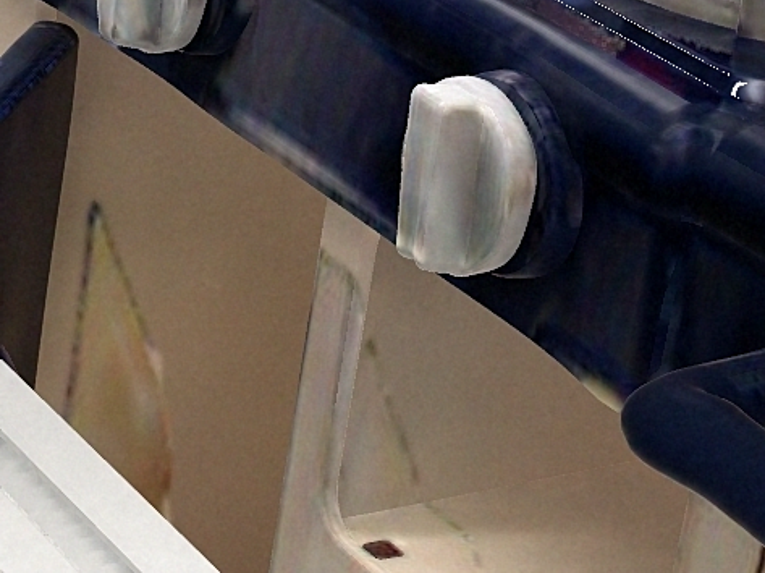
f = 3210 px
how long is the knob near (464, 120)
(Unit: inches) Roughly is fine. 1
Please tell me the depth of the knob near (464, 120) as seen from the camera. (Unit: inches) Roughly is fine. 18
